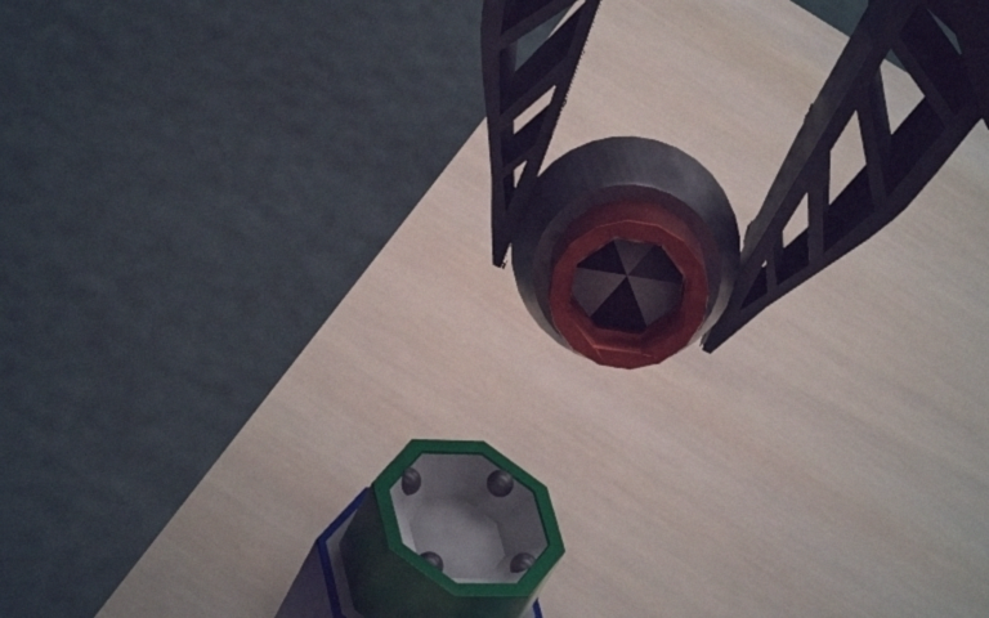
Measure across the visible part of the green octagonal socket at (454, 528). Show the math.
Physical size ≈ 3.3 cm
Edge pixels: (346, 528), (558, 528)
Size in pixels = 558 − 346 = 212 px
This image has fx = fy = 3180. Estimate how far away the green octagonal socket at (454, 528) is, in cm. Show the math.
Distance = focal length × physical size / size in pixels = 3180 × 3.3 / 212 = 49.5 cm
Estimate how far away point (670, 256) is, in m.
0.450
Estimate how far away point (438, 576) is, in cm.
48.3
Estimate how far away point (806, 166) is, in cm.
44.9
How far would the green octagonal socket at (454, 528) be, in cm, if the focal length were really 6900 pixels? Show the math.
Distance = focal length × physical size / size in pixels = 6900 × 3.3 / 212 = 107.4 cm
